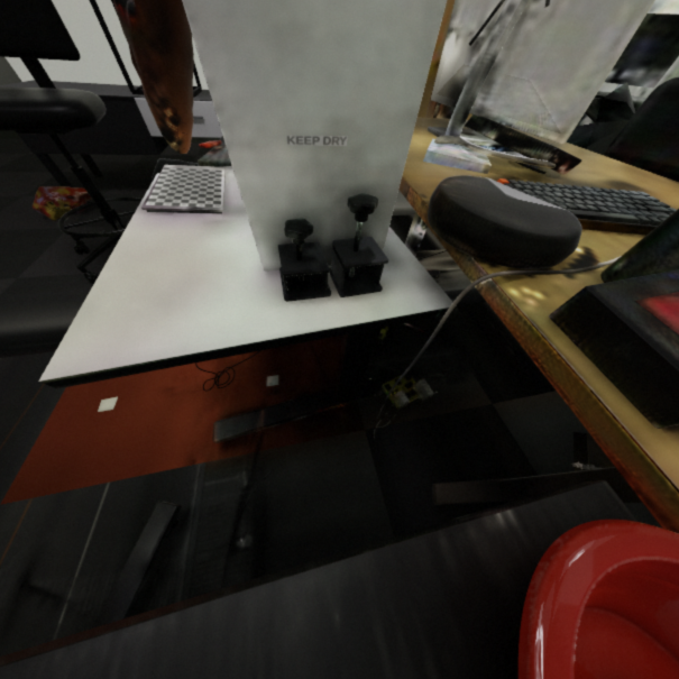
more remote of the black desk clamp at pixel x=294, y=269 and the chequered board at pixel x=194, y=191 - the chequered board
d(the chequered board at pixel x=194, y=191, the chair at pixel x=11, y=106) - 37 inches
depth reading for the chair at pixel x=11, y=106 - 30 inches
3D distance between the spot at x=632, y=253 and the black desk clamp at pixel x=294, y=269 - 17 inches
